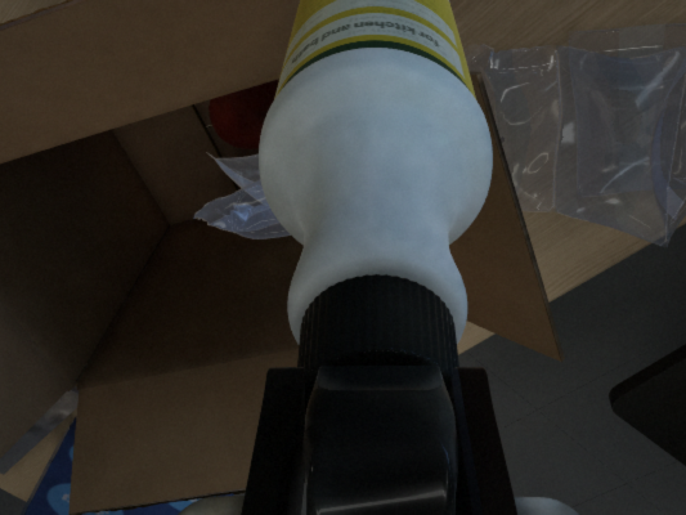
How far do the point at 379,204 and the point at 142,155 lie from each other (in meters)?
0.635

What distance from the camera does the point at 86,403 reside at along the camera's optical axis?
0.563 meters

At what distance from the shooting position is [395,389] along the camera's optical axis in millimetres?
92

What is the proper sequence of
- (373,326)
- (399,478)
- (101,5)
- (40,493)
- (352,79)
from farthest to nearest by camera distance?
1. (40,493)
2. (101,5)
3. (352,79)
4. (373,326)
5. (399,478)

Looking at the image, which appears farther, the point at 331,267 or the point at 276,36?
the point at 276,36

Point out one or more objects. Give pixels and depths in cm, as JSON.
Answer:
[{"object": "white spray bottle", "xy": [379, 84], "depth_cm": 16.8}, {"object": "plastic air pillow bag", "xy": [618, 93], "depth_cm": 55.0}]

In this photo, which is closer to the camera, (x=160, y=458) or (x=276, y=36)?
(x=276, y=36)

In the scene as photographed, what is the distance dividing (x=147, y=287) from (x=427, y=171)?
0.558m

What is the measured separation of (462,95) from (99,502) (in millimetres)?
481

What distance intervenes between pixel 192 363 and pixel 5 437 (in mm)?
151

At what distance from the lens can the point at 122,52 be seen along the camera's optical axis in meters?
0.351

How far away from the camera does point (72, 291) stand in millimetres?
597

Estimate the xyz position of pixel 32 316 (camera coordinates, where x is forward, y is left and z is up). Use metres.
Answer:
(0.546, 0.252, -0.048)

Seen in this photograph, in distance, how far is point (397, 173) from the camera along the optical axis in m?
0.155

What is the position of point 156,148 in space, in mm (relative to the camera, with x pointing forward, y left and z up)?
(721, 202, 118)

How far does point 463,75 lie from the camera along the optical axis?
195 mm

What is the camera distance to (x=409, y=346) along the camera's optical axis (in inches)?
4.58

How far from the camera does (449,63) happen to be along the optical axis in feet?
0.620
